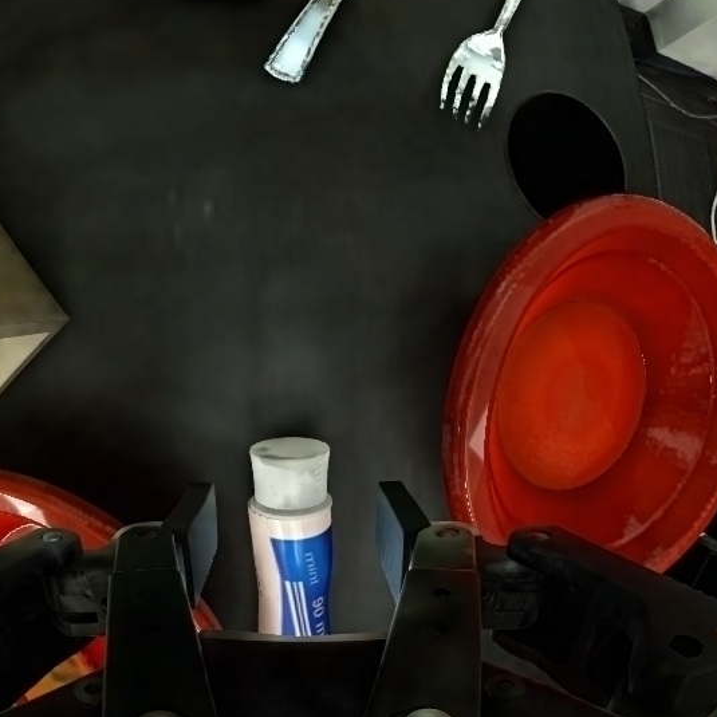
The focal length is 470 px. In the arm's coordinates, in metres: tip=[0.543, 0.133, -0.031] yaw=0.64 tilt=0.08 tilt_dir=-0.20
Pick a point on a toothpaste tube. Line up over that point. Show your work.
Toothpaste tube: pixel (279, 560)
Where the gripper would land: (293, 484)
Gap right in the picture ≈ -0.005 m
Gap up in the picture ≈ -0.030 m
Picture right, in the arm's axes = (cos(yaw), sin(yaw)) = (cos(0.64), sin(0.64)) = (0.802, 0.597)
Picture up, in the arm's axes = (-sin(yaw), cos(yaw)) = (-0.597, 0.802)
Move = gap right × picture right + gap up × picture up = -0.005 × (0.802, 0.597) + (-0.030) × (-0.597, 0.802) = (0.014, -0.027) m
New position = tip + move = (0.543, 0.133) + (0.014, -0.027) = (0.557, 0.106) m
Length of the move = √(0.014² + (-0.027)²) = 0.030 m
Lined up already (within 0.02 m)? 0.030 ≥ 0.02, so no
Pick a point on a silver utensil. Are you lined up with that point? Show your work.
Silver utensil: pixel (296, 52)
Where the gripper would land: (293, 484)
Gap right in the picture ≈ 0.002 m
Gap up in the picture ≈ 0.172 m
Picture right, in the arm's axes = (cos(yaw), sin(yaw)) = (cos(0.64), sin(0.64)) = (0.802, 0.597)
Picture up, in the arm's axes = (-sin(yaw), cos(yaw)) = (-0.597, 0.802)
Move = gap right × picture right + gap up × picture up = 0.002 × (0.802, 0.597) + 0.172 × (-0.597, 0.802) = (-0.101, 0.139) m
New position = tip + move = (0.543, 0.133) + (-0.101, 0.139) = (0.442, 0.272) m
Length of the move = √((-0.101)² + 0.139²) = 0.172 m
Lined up (within 0.02 m)? 0.172 ≥ 0.02, so no
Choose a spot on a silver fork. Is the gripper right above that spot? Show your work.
Silver fork: pixel (484, 47)
Where the gripper would land: (293, 484)
Gap right in the picture ≈ 0.090 m
Gap up in the picture ≈ 0.188 m
Picture right, in the arm's axes = (cos(yaw), sin(yaw)) = (cos(0.64), sin(0.64)) = (0.802, 0.597)
Picture up, in the arm's axes = (-sin(yaw), cos(yaw)) = (-0.597, 0.802)
Move = gap right × picture right + gap up × picture up = 0.090 × (0.802, 0.597) + 0.188 × (-0.597, 0.802) = (-0.040, 0.205) m
New position = tip + move = (0.543, 0.133) + (-0.040, 0.205) = (0.503, 0.338) m
Length of the move = √((-0.040)² + 0.205²) = 0.209 m
Lined up (within 0.02 m)? 0.209 ≥ 0.02, so no
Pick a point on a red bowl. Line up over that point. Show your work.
Red bowl: pixel (661, 371)
Where the gripper would land: (293, 484)
Gap right in the picture ≈ 0.189 m
Gap up in the picture ≈ 0.034 m
Picture right, in the arm's axes = (cos(yaw), sin(yaw)) = (cos(0.64), sin(0.64)) = (0.802, 0.597)
Picture up, in the arm's axes = (-sin(yaw), cos(yaw)) = (-0.597, 0.802)
Move = gap right × picture right + gap up × picture up = 0.189 × (0.802, 0.597) + 0.034 × (-0.597, 0.802) = (0.131, 0.140) m
New position = tip + move = (0.543, 0.133) + (0.131, 0.140) = (0.674, 0.273) m
Length of the move = √(0.131² + 0.140²) = 0.192 m
Lined up already (within 0.02 m)? 0.192 ≥ 0.02, so no
